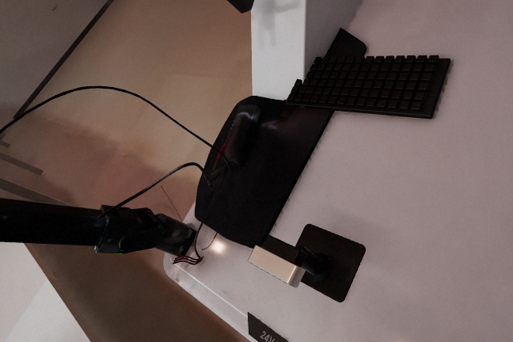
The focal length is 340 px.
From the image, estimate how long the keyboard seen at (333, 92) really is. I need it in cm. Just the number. 25.7
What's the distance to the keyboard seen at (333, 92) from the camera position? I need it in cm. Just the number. 61.7
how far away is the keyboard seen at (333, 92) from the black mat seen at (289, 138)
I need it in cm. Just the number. 11.9
